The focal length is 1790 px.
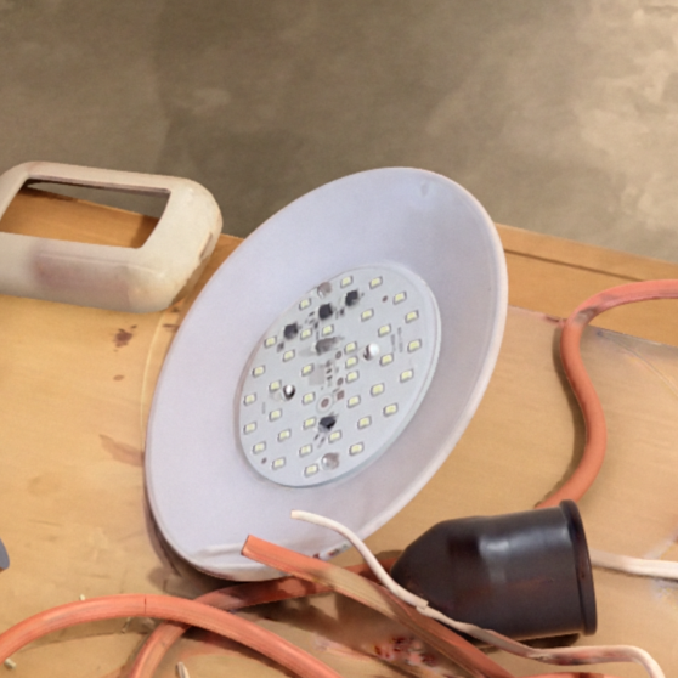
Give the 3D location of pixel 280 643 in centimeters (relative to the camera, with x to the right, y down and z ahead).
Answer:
(-1.8, 9.5, 55.7)

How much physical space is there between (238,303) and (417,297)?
3.24 inches

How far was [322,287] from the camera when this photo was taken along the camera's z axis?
0.619m

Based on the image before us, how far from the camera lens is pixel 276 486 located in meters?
0.590

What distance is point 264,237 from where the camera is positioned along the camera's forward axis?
645 mm

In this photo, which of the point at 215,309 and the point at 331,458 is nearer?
the point at 331,458

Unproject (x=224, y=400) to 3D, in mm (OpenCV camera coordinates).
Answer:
(-40, 22, 629)

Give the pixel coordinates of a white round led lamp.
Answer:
(288, 411)

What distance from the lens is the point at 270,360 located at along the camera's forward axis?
621 mm

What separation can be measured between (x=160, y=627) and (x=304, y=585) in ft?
0.155

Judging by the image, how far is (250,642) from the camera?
1.831 ft

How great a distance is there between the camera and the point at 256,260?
0.645 metres

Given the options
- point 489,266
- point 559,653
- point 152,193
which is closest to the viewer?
point 559,653

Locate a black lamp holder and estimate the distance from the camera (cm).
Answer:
(489, 564), 53.0 cm

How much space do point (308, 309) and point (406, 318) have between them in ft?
0.159

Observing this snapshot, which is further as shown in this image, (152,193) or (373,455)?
(152,193)

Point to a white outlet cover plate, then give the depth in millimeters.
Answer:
(157, 270), 675 millimeters

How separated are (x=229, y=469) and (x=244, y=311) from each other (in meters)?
0.063

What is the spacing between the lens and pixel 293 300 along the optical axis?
2.076ft

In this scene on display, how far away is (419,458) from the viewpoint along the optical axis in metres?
0.545
